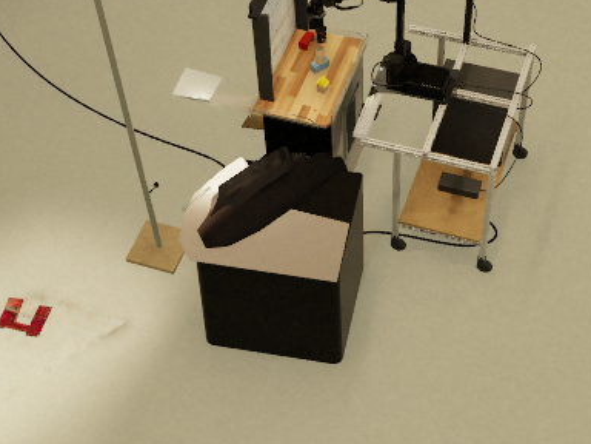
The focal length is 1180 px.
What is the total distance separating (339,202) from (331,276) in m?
0.274

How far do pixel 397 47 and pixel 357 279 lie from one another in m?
0.786

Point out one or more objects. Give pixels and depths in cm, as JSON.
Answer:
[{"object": "bin", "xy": [285, 273], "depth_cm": 341.3}]

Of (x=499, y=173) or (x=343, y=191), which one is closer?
(x=343, y=191)

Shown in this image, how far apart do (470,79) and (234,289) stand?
1.056 meters

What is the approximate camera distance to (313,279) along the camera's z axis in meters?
3.423

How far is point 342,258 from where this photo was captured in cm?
344.0

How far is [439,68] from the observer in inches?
145.48

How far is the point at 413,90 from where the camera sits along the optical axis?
145.28 inches

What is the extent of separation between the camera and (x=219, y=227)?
3.501 meters

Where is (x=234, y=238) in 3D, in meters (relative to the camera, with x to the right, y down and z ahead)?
(-0.180, 0.048, 3.484)

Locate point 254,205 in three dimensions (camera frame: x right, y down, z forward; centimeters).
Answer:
(-12.2, -4.8, 353.4)

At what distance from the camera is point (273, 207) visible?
3.533m

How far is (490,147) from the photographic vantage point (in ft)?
12.979

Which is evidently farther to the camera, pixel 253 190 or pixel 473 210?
pixel 473 210

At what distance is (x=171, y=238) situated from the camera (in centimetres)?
410.6

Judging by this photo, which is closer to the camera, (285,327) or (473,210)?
(285,327)

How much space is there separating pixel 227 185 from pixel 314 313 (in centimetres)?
47.1
